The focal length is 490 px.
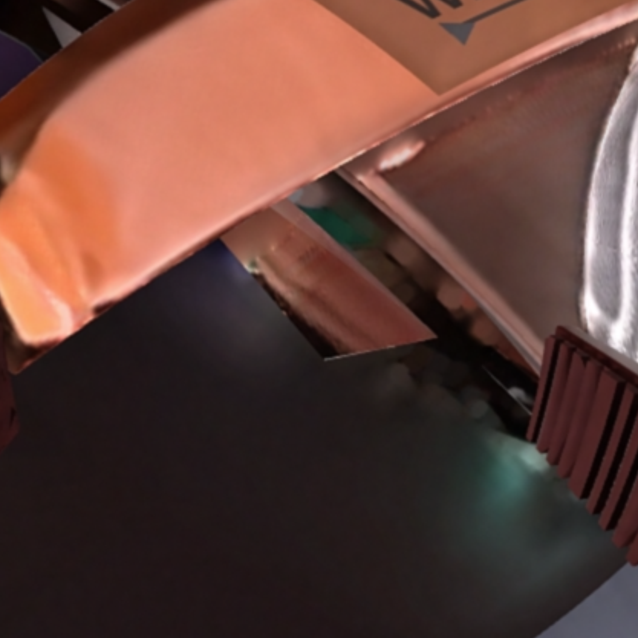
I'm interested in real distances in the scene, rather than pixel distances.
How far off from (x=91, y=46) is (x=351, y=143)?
73mm

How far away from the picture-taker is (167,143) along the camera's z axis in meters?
0.114

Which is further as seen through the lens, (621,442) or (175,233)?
(175,233)

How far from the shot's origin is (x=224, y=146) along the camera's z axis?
0.116 meters

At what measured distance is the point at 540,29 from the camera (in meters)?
0.113

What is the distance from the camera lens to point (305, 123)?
11.6 centimetres

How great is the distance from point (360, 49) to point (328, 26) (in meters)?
0.010

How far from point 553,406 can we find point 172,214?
0.318 ft

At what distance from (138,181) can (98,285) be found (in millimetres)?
30

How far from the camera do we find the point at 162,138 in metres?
0.114

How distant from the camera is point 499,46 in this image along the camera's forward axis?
0.114m

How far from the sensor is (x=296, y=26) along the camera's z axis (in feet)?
0.358

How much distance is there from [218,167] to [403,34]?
5.9 cm

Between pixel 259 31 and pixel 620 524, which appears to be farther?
pixel 259 31

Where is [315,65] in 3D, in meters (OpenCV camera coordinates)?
(0.000, -0.064, 0.112)

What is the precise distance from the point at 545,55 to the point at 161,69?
4.13 inches

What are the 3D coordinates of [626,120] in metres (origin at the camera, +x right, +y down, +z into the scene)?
(0.110, -0.070, 0.142)

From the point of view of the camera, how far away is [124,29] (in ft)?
0.343

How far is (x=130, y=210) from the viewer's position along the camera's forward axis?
118 millimetres

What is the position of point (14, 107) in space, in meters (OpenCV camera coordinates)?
(-0.080, -0.058, 0.106)
